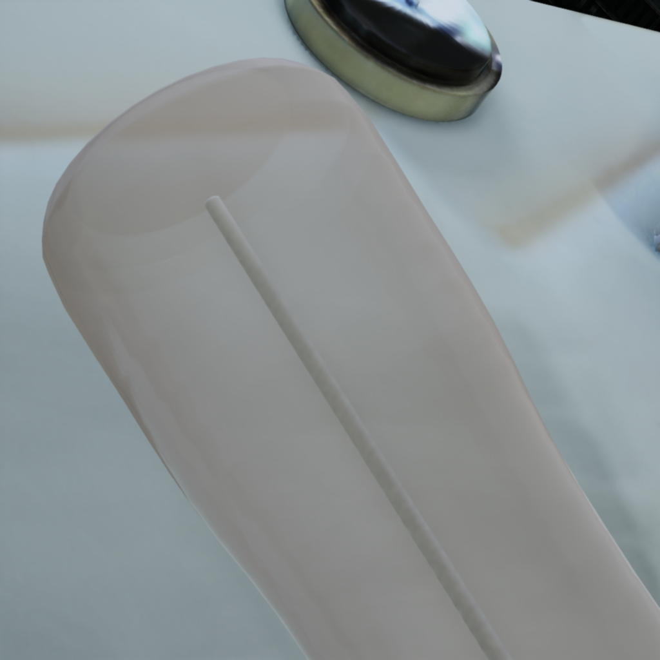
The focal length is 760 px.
Query: Could you estimate how far the surface at x=659, y=216 is from the camera? A rough figure will do.
Result: approx. 0.32 meters
Query: The translucent container at pixel x=356, y=406: less than 0.2 meters from camera? Answer yes or no.
Result: yes
Query: Distance of the surface at x=659, y=216 relative to the translucent container at pixel x=356, y=406? A rough figure will do.
Result: approx. 0.26 meters
Query: Give me the range from the camera to the surface at x=182, y=587. A rough figure will do.
Result: approx. 0.15 meters
Query: Ranking the surface at x=5, y=8 and the surface at x=210, y=641 by distance from the camera, which comes out farther?
Result: the surface at x=5, y=8
Query: From the viewpoint of this shot, is the surface at x=461, y=238 under 0.4 meters away? Answer yes or no.
Result: yes
Query: Depth estimate for the surface at x=319, y=38, please. A rough figure will do.
Result: approx. 0.27 meters
Query: How far are the surface at x=461, y=238 and the surface at x=5, y=8 from each other? A rough figure will do.
Result: approx. 0.15 meters
